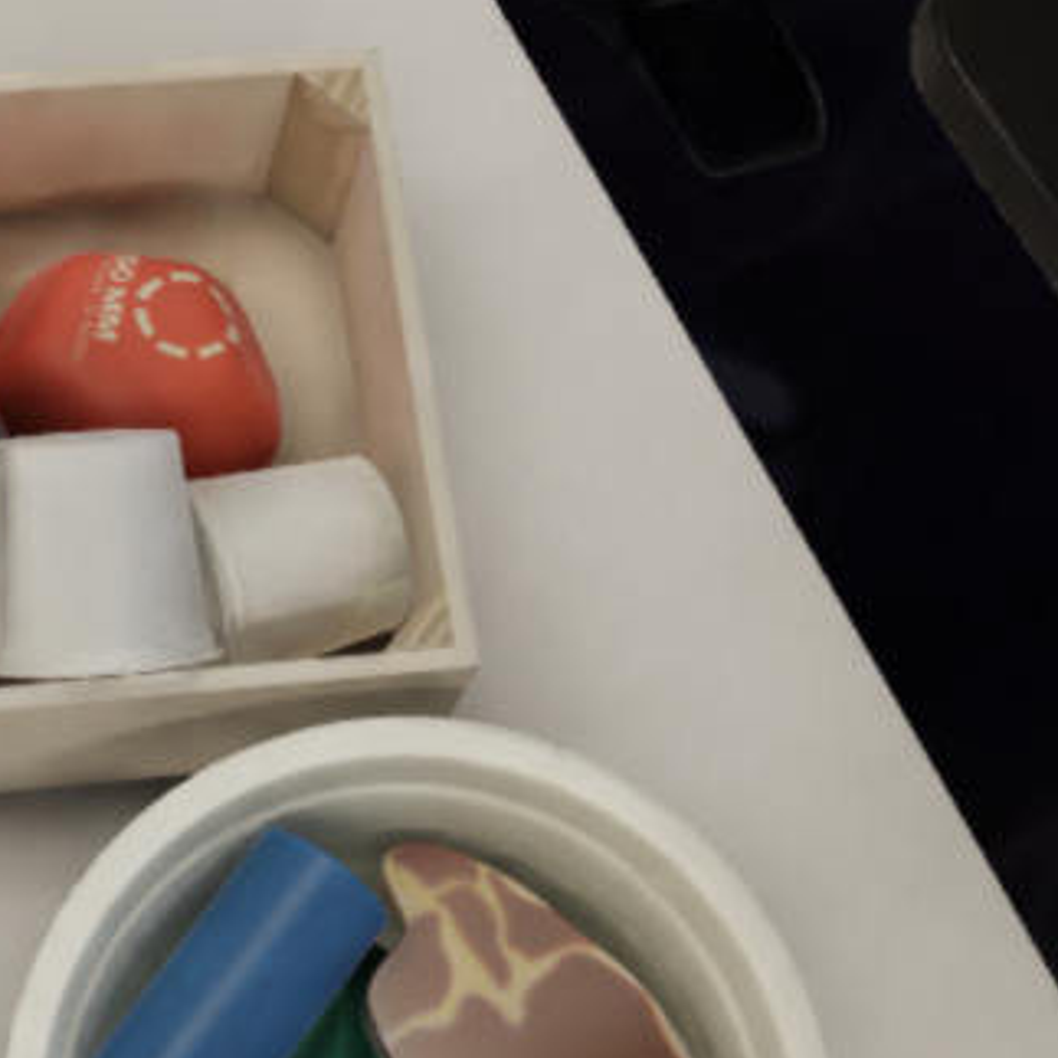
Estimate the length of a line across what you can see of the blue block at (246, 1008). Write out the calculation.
True size ≈ 2.9 cm
Endpoints: (173, 953), (297, 1046)
Apparent size = √((297 - 173)² + (1046 - 953)²) = 155 px
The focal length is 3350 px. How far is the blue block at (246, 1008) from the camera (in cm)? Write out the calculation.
Distance = focal length · true size / apparent size = 3350 · 2.9 / 155 = 62.7 cm
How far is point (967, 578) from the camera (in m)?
1.532
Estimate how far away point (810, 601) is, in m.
0.713
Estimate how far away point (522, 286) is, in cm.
73.0
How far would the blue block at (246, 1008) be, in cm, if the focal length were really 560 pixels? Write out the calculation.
Distance = focal length · true size / apparent size = 560 · 2.9 / 155 = 10.5 cm
